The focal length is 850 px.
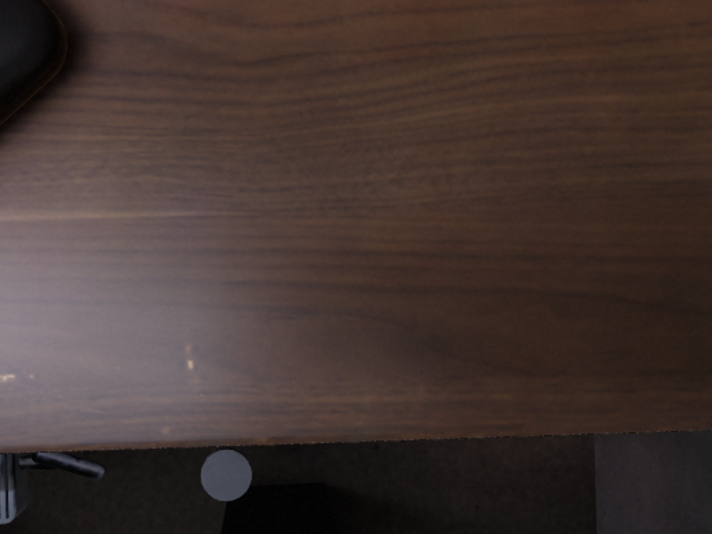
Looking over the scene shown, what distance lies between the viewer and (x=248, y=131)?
39.7 centimetres

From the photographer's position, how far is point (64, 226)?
0.387 m

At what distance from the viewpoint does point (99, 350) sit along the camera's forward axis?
38.9cm

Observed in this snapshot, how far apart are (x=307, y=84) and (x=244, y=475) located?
2.052 ft

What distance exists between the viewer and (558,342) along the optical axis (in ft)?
1.349

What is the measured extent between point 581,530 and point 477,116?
41.20 inches

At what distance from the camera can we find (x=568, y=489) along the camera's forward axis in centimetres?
130.4

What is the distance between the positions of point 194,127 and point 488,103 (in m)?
0.141

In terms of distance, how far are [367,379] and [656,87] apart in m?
0.198

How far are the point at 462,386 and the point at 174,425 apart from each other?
0.136m

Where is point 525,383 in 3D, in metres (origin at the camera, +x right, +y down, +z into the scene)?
(0.079, 0.054, 0.409)

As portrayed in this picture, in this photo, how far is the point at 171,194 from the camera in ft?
1.288

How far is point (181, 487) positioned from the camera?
124.5 centimetres

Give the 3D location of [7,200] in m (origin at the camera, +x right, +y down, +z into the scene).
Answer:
(-0.164, -0.031, 0.385)

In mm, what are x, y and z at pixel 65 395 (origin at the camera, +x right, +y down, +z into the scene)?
(-135, 60, 387)

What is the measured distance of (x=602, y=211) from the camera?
0.414m

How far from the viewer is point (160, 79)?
0.393 metres

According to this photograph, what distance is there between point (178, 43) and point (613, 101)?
0.691ft
